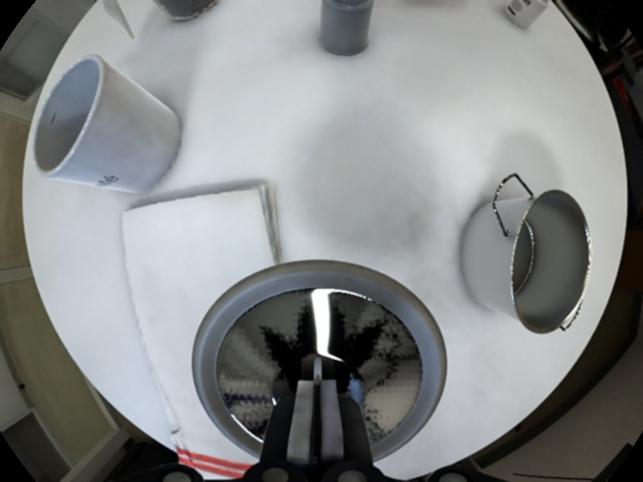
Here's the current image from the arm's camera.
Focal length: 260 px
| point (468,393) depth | 7.5 inches |
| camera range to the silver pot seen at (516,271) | 7.2 inches |
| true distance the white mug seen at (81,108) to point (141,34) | 5.7 inches |
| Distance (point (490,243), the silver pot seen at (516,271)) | 3.2 inches |
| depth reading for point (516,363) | 7.4 inches |
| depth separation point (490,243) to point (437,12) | 1.2 inches |
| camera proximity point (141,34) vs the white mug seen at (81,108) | the white mug seen at (81,108) |
